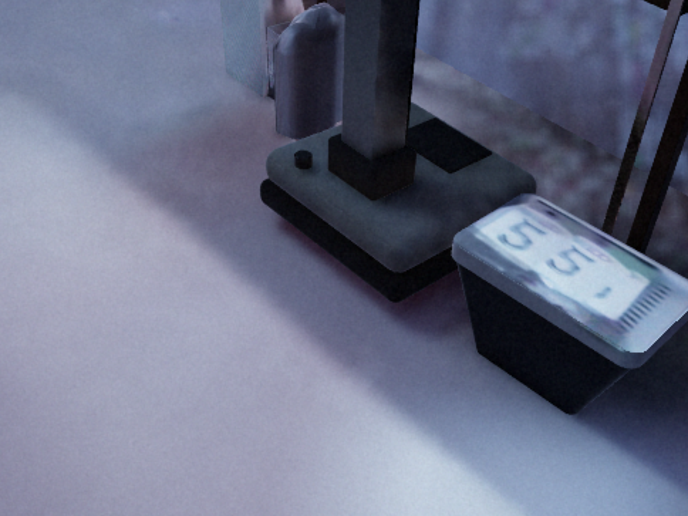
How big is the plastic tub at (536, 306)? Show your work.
Real span ~ 44.2 cm
Opposite edges: (460, 231), (646, 360)
Apparent span = sqrt((646 - 460)**2 + (360 - 231)**2) = 226 px
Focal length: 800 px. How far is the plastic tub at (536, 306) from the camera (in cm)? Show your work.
Depth = focal length * real span / apparent span = 800 * 44.2 / 226 = 156.5 cm
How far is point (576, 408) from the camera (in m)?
1.595
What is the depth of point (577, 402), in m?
1.575
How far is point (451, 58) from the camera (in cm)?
267.3
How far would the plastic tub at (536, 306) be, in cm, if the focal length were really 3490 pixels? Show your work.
Depth = focal length * real span / apparent span = 3490 * 44.2 / 226 = 682.6 cm
